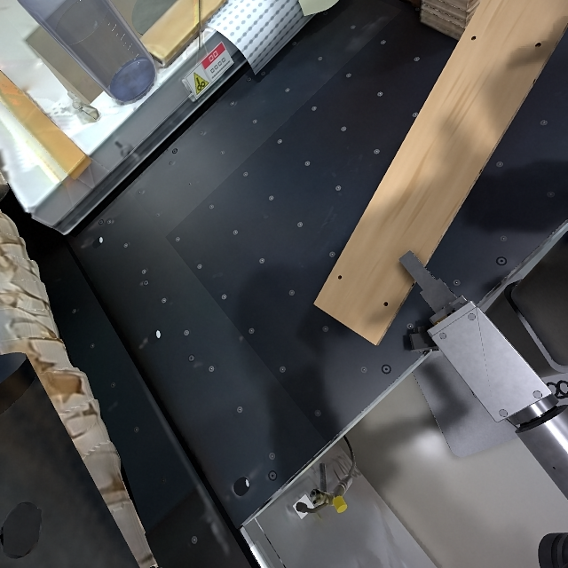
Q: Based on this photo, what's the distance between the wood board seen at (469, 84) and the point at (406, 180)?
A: 114 mm
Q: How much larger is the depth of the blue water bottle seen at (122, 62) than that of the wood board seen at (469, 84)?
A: 174 mm
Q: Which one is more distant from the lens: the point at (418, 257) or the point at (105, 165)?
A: the point at (105, 165)
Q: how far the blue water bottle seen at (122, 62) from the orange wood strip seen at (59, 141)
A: 181 mm
